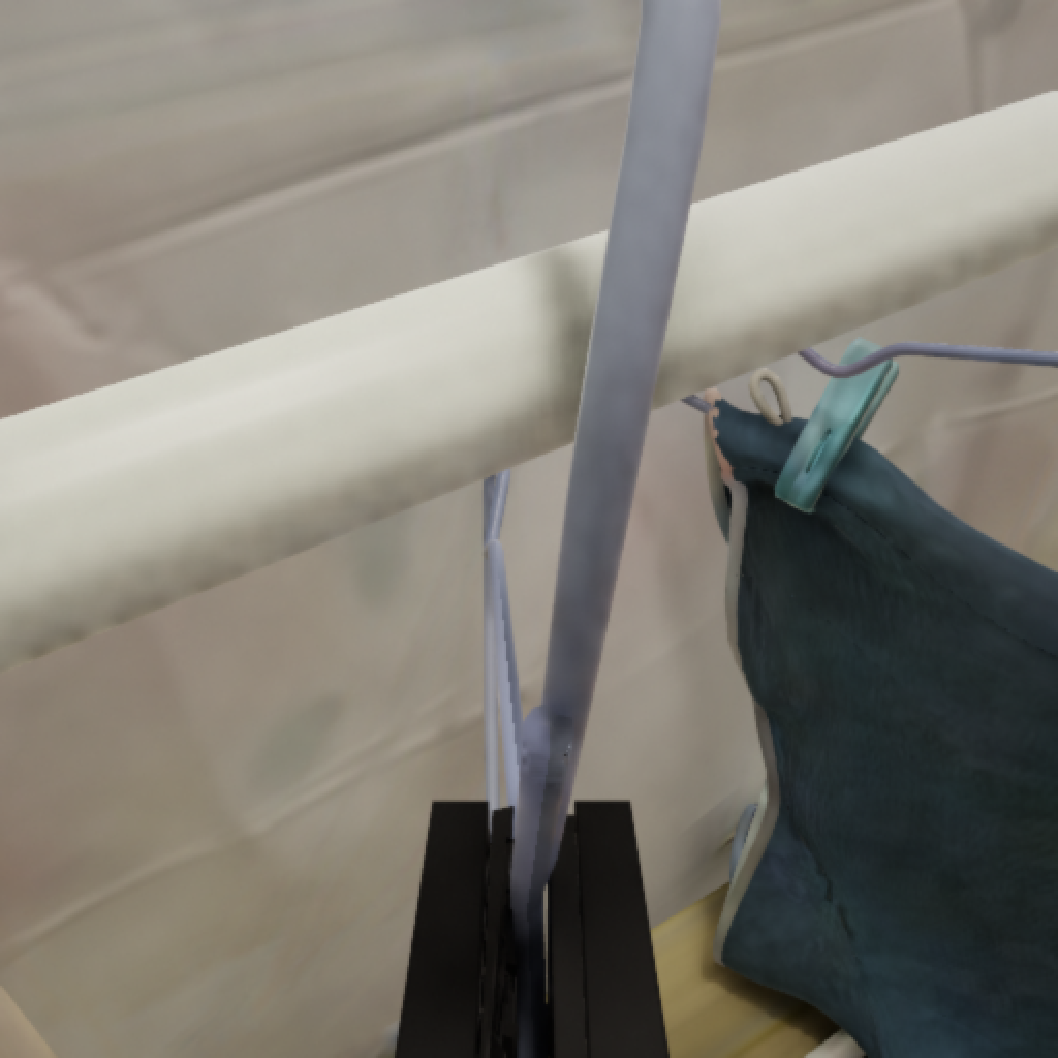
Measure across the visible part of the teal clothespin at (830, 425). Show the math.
Real span ≈ 1.5 cm
Edge pixels: (812, 415), (853, 439)
Apparent span = √((853 − 812)² + (439 − 415)²) = 48 px
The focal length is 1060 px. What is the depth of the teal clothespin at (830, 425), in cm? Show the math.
Depth = focal length × real span ÷ apparent span = 1060 × 1.5 ÷ 48 = 33.1 cm
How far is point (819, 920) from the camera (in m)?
0.440
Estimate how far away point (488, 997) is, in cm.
10.1
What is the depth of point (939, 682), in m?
0.351
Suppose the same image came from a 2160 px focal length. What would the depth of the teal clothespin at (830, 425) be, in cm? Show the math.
Depth = focal length × real span ÷ apparent span = 2160 × 1.5 ÷ 48 = 67.5 cm
